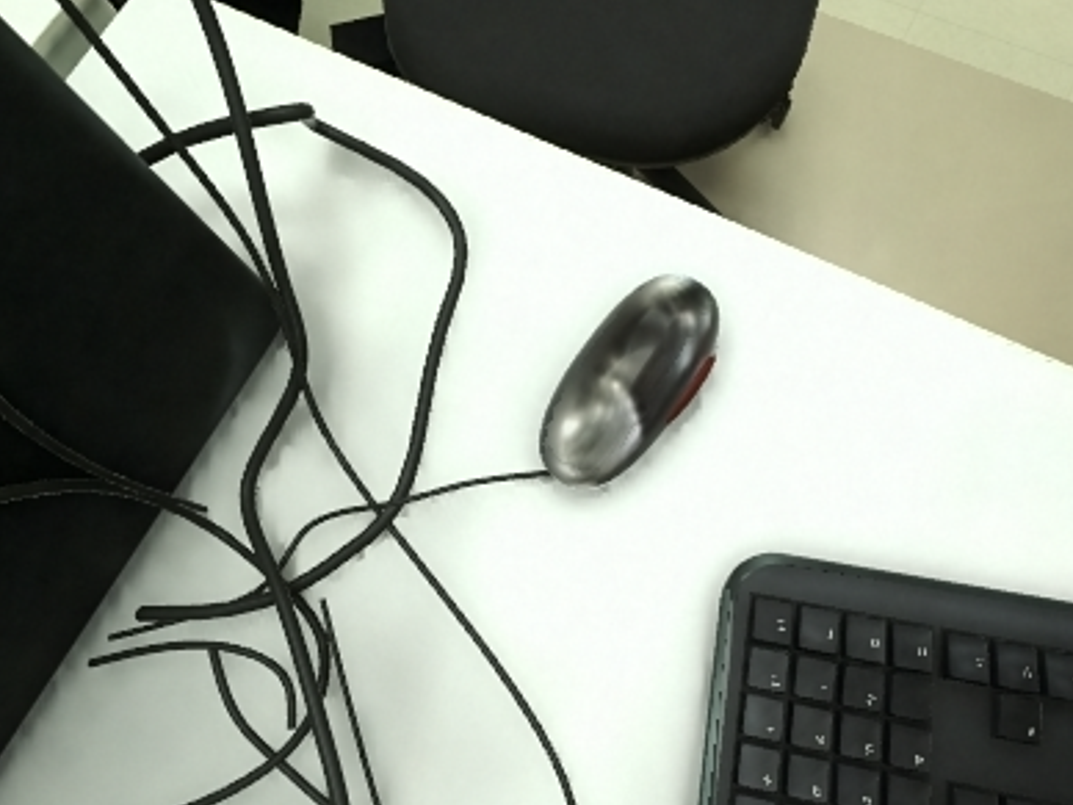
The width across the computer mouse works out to 0.054 m.
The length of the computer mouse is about 0.112 m.
